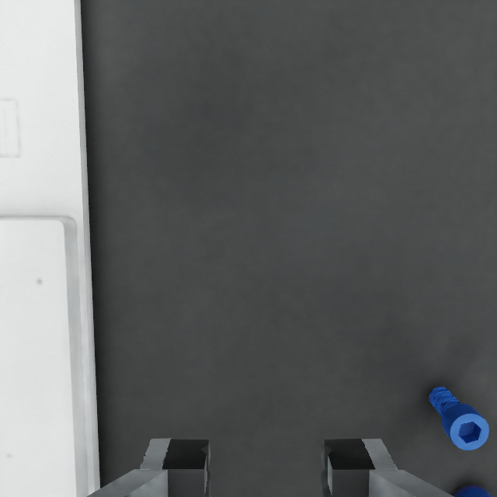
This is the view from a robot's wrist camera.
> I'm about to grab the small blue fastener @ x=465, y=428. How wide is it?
0.5 inches
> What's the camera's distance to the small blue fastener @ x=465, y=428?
7.0 inches
